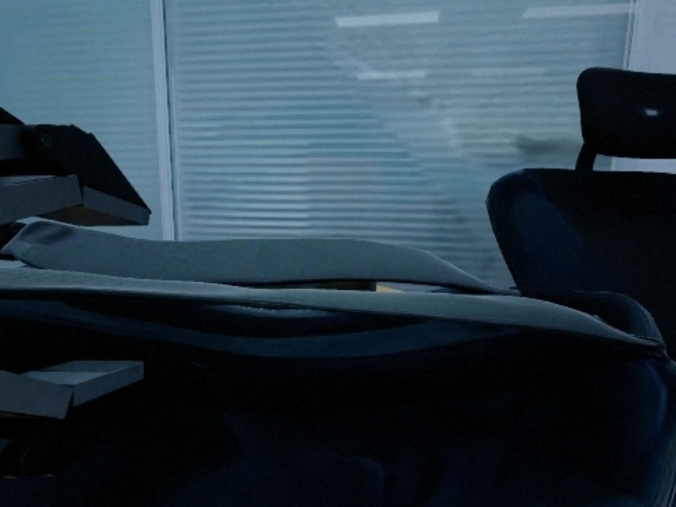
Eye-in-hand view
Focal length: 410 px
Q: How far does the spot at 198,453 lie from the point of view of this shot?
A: Estimated at 183 mm.
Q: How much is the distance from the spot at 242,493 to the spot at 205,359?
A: I'd say 115 mm.
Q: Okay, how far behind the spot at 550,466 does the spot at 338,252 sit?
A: Around 183 mm deeper.
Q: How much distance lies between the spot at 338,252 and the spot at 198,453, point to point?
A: Approximately 183 mm.
